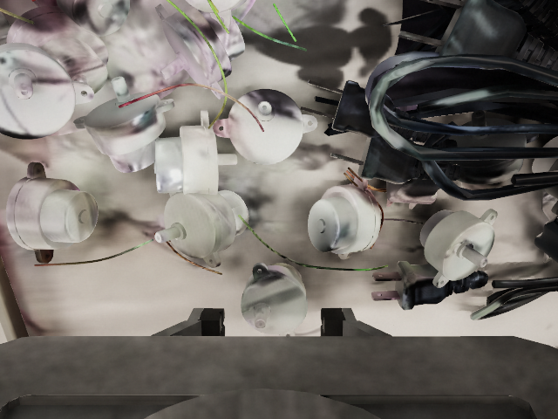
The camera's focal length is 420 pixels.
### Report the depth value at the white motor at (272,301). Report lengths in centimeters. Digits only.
21.3

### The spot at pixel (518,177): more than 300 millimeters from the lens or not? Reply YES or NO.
NO

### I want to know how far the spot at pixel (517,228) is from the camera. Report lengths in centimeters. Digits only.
23.2

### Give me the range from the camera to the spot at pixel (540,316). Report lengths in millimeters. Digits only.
250

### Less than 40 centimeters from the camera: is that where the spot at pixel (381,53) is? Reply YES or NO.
YES

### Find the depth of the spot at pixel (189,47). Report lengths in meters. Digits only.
0.167

